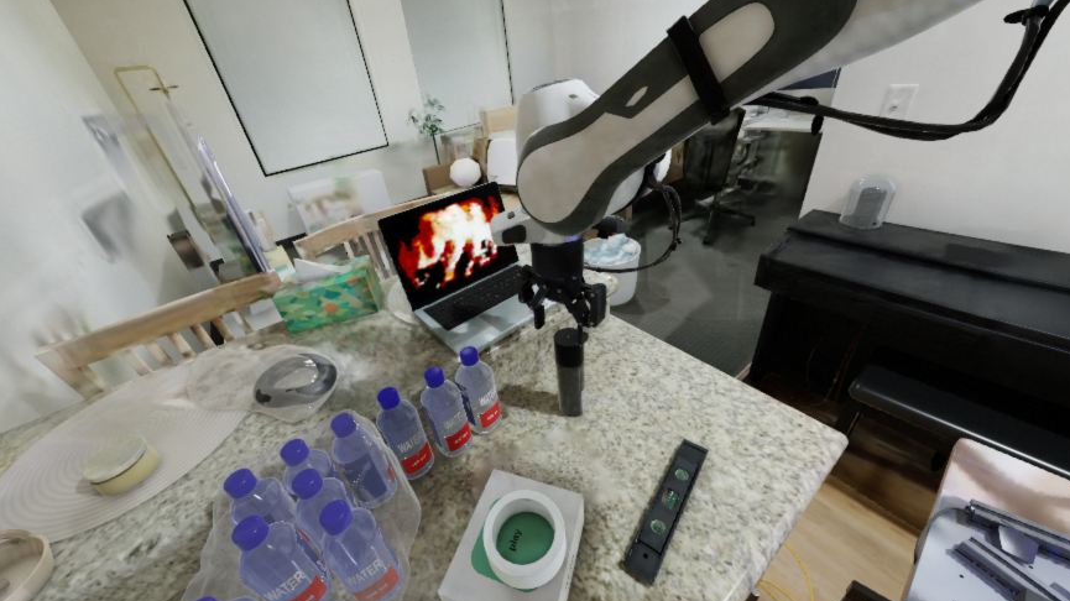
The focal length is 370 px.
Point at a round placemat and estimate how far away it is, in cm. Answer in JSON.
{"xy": [40, 489], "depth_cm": 56.7}
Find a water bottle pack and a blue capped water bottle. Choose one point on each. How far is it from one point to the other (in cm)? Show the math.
Water bottle pack: pixel (312, 595), depth ≈ 34.8 cm
Blue capped water bottle: pixel (481, 375), depth ≈ 63.3 cm
Gap in the image plane ≈ 19.4 cm
Depth gap = 63.3 - 34.8 = 28.5 cm
Total distance = sqrt(gap in the image plane^2 + depth gap^2) = sqrt(19.4^2 + 28.5^2) = 34.5 cm
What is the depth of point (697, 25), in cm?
22.8
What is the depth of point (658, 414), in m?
0.686
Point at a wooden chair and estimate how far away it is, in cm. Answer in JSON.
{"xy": [140, 329], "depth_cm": 76.9}
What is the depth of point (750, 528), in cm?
51.2
